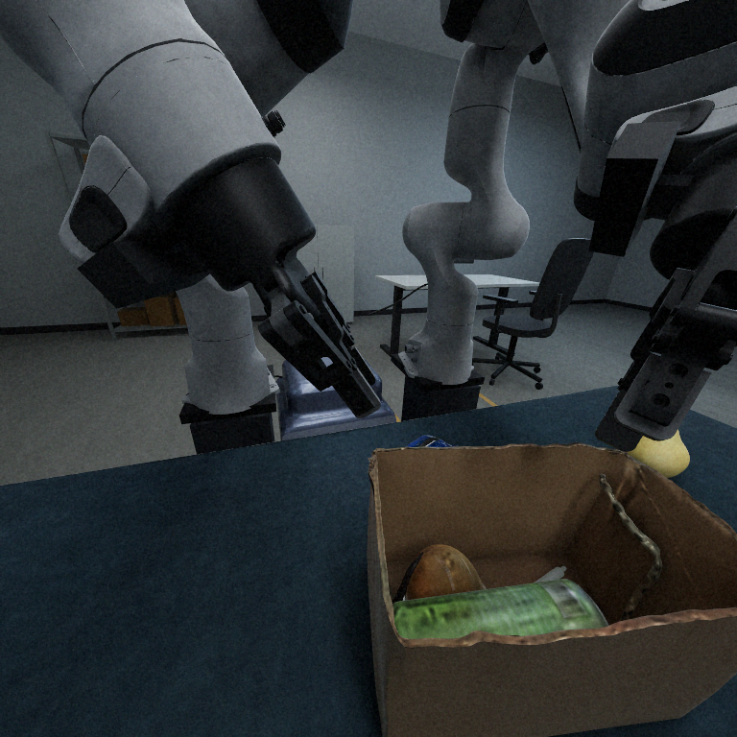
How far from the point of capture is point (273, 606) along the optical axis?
0.284 m

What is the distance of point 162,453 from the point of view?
5.130 ft

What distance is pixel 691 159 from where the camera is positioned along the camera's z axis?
18.3 cm

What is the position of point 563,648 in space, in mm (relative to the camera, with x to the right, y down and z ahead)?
(96, 138, 146)

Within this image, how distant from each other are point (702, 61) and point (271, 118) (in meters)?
0.266

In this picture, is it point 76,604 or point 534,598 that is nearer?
point 534,598

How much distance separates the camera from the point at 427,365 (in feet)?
2.332

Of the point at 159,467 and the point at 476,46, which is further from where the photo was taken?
the point at 476,46

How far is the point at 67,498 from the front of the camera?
390 mm

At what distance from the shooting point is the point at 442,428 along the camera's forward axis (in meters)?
0.562

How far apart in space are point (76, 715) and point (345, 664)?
0.647 feet

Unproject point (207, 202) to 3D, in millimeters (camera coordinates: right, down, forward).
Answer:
(-83, -86, 154)

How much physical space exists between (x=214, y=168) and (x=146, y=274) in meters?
0.068

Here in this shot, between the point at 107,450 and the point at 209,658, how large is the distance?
1.831 meters

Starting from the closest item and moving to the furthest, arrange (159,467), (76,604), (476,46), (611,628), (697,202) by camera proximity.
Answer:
(611,628) → (697,202) → (76,604) → (159,467) → (476,46)

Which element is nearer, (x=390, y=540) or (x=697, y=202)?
(x=697, y=202)

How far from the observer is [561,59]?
13.21 inches

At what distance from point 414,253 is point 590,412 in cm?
51.2

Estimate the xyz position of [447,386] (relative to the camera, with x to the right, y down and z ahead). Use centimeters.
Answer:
(19.1, 4.3, 71.3)

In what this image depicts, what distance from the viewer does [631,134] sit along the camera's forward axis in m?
0.177

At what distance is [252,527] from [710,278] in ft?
1.427

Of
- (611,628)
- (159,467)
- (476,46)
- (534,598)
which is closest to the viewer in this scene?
(611,628)

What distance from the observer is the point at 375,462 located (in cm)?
24.7
